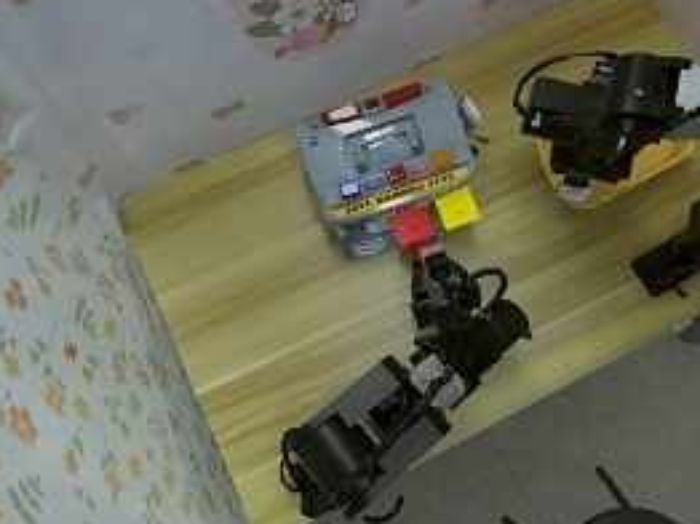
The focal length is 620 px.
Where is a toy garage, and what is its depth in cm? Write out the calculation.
Location: (396, 199)
Endpoints: (318, 195), (470, 144)
Apparent size = sqrt((470 - 318)^2 + (195 - 144)^2) = 160 px
Real size ≈ 23.0 cm
Distance from the camera = focal length * real size / apparent size = 620 * 23.0 / 160 = 89.1 cm
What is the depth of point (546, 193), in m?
1.034
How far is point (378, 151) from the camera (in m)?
0.898
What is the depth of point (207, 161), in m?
1.023
